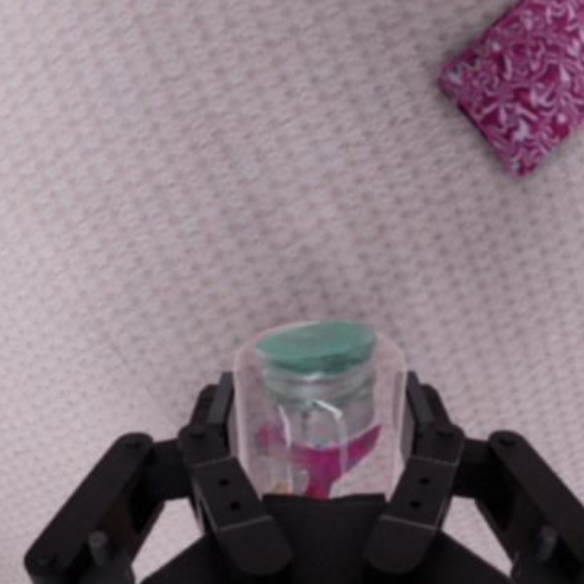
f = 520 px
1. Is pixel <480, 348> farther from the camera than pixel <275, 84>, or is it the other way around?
Pixel <480, 348>.
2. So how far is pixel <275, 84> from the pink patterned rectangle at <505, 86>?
Roughly 96 mm.
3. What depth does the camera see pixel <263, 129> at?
Roughly 208 mm.
